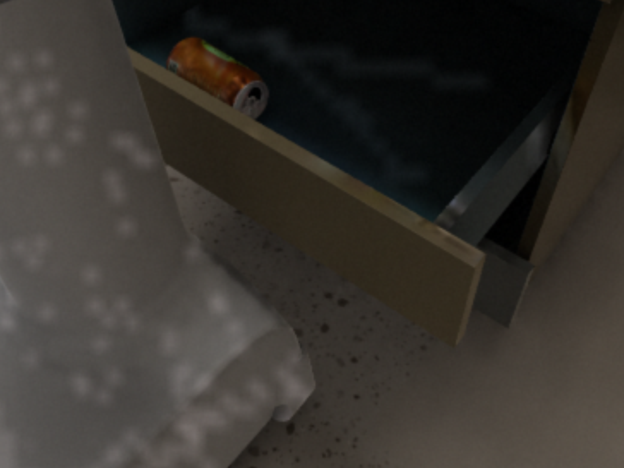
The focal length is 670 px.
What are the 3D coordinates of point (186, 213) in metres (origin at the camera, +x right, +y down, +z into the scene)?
(-0.213, -0.036, 1.189)

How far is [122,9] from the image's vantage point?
89.0 cm

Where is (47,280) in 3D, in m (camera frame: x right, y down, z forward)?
(-0.226, 0.039, 0.615)

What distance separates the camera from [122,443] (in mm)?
644

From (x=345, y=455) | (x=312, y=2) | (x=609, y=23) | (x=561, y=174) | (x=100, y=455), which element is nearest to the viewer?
(x=609, y=23)

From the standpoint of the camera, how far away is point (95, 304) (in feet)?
2.124

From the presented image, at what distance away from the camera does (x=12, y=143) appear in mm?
494

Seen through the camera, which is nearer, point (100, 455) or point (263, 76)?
point (100, 455)

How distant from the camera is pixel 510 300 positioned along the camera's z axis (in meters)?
0.895

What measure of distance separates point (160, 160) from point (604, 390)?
716 millimetres

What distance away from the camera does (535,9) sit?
0.960m

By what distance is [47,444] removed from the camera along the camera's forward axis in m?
0.646

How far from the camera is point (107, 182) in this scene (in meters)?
0.557

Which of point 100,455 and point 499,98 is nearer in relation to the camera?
point 100,455

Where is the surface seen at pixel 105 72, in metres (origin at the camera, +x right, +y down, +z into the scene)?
(-0.148, -0.118, 0.507)

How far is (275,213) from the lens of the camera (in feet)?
2.335

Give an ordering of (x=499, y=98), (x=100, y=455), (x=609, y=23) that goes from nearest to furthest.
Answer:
(x=609, y=23), (x=100, y=455), (x=499, y=98)

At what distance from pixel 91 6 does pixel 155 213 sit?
0.207m

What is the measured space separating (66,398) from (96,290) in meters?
0.118

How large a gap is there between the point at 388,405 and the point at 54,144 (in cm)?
61.8

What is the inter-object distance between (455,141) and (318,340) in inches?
15.39

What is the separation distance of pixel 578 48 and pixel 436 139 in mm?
291

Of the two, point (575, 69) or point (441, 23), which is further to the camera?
point (441, 23)
